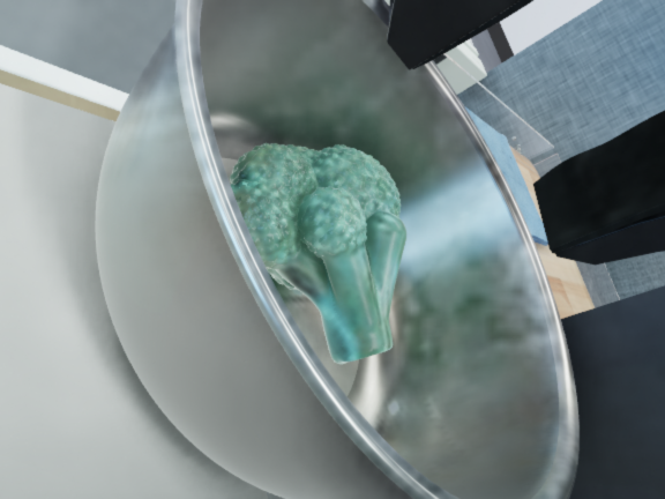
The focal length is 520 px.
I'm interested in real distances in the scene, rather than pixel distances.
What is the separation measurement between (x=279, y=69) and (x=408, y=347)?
8.5 cm

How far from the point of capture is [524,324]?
0.14 m

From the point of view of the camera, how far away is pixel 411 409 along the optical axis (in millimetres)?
137

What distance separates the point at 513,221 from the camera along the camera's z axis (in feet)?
0.49

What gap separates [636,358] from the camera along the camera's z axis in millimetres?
145

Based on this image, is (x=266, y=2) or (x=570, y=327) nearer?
(x=266, y=2)

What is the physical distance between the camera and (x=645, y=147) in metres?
0.11

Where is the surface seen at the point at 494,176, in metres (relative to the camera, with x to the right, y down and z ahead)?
(0.047, -0.021, 0.151)

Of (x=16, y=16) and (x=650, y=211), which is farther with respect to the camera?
(x=16, y=16)

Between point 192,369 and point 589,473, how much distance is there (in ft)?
0.43

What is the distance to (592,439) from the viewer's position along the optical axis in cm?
14.9

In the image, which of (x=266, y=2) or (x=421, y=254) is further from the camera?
(x=421, y=254)

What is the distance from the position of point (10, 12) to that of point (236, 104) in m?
0.46

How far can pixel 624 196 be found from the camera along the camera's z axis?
0.11 meters

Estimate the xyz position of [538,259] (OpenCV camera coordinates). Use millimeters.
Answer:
(57, 3, 145)

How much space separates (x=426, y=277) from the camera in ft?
0.53

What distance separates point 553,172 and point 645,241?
0.03 meters
